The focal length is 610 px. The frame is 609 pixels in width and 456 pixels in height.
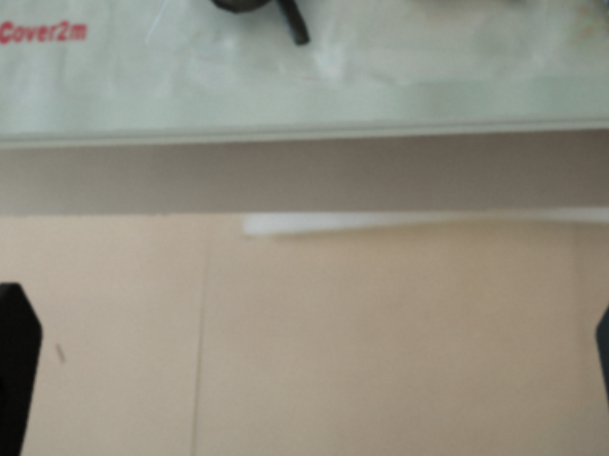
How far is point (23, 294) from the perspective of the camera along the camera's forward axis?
0.334ft

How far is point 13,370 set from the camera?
0.10 meters

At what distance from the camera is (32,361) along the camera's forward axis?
105 mm

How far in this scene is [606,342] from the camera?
0.344ft

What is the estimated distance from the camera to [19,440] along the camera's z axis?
100 mm

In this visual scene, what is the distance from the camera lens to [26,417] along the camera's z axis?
0.10 meters

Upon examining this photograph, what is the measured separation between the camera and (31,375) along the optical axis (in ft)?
0.34

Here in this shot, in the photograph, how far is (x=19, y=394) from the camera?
100mm
